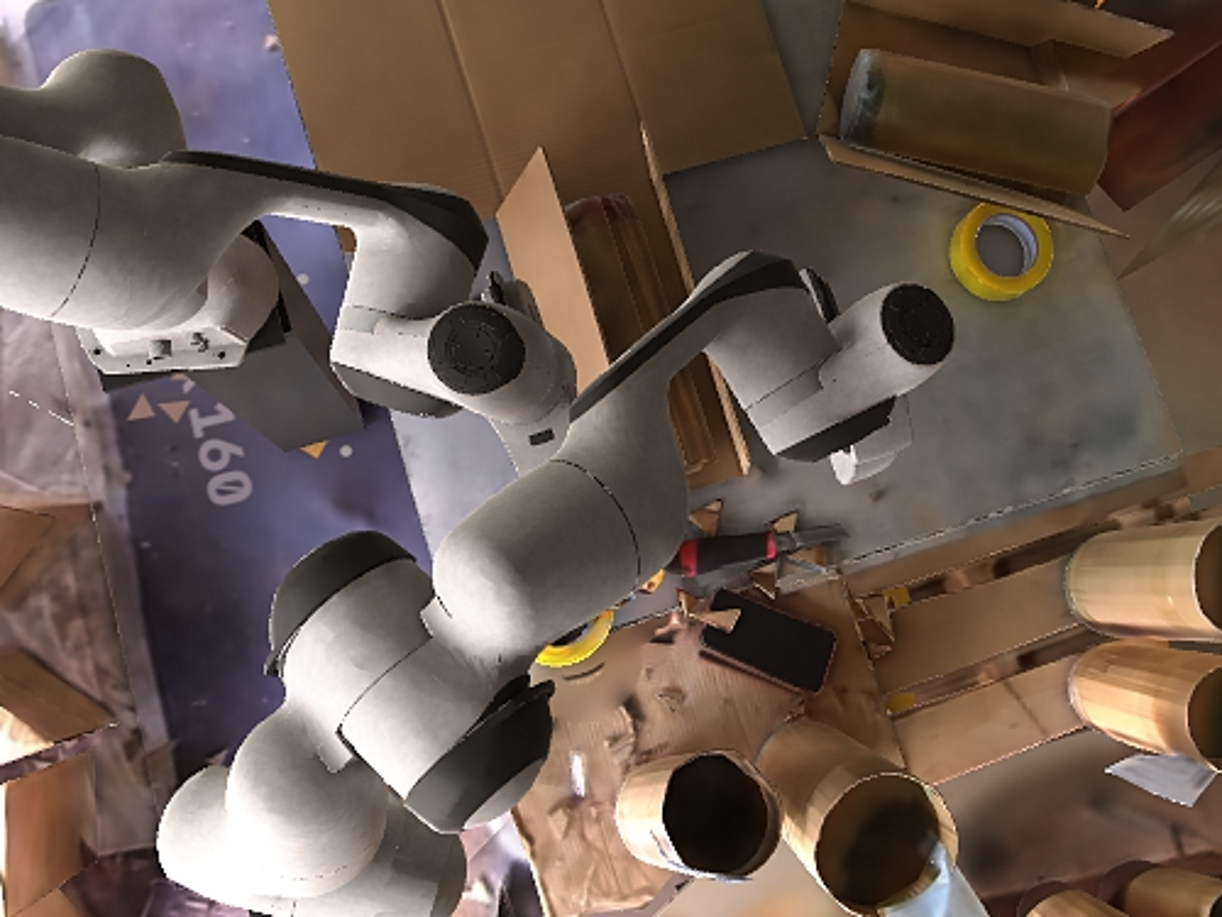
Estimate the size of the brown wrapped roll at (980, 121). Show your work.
Real span ~ 33.2 cm
Edge pixels: (845, 92), (1108, 150)
Span in pixels = sqrt((1108 - 845)**2 + (150 - 92)**2) = 269 px
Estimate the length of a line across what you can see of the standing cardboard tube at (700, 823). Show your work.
Real span ~ 12.1 cm
Edge pixels: (700, 753), (700, 877)
Span in pixels = 877 - 753 = 124 px
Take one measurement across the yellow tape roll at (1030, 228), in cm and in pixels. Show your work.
Real span ~ 12.8 cm
Edge pixels: (951, 241), (1048, 267)
Span in pixels = sqrt((1048 - 951)**2 + (267 - 241)**2) = 100 px
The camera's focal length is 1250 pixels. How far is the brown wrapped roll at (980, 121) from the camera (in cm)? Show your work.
Distance from the camera = focal length * real span / span in pixels = 1250 * 33.2 / 269 = 154.3 cm
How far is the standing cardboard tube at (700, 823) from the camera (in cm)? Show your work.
Distance from the camera = focal length * real span / span in pixels = 1250 * 12.1 / 124 = 122.0 cm
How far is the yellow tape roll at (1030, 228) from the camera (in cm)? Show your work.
Distance from the camera = focal length * real span / span in pixels = 1250 * 12.8 / 100 = 160.0 cm
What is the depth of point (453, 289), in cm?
99.9
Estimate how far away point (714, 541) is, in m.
1.49
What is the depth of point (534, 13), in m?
1.56
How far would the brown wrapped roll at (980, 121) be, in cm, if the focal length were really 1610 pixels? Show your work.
Distance from the camera = focal length * real span / span in pixels = 1610 * 33.2 / 269 = 198.7 cm
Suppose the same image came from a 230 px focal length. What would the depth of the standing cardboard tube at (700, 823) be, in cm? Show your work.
Distance from the camera = focal length * real span / span in pixels = 230 * 12.1 / 124 = 22.4 cm
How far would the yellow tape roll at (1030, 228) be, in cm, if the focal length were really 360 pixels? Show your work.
Distance from the camera = focal length * real span / span in pixels = 360 * 12.8 / 100 = 46.1 cm
